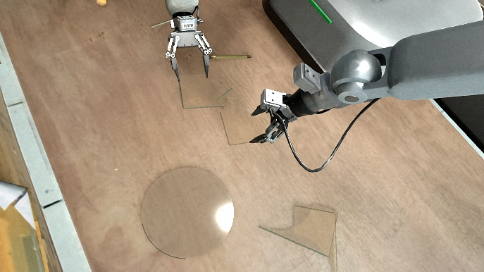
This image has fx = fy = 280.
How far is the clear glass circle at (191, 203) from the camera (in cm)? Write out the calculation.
Real size ≈ 22.2 cm
Endpoints: (166, 254), (207, 172)
Apparent size = √((207 − 166)² + (254 − 172)²) = 92 px
Depth = focal length × real size / apparent size = 280 × 22.2 / 92 = 67.6 cm
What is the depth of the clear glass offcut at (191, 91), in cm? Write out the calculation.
Real size ≈ 9.4 cm
Endpoints: (179, 92), (214, 90)
Apparent size = √((214 − 179)² + (92 − 90)²) = 35 px
Depth = focal length × real size / apparent size = 280 × 9.4 / 35 = 75.2 cm
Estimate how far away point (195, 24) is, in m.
0.660
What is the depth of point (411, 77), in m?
0.447
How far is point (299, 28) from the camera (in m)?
0.867
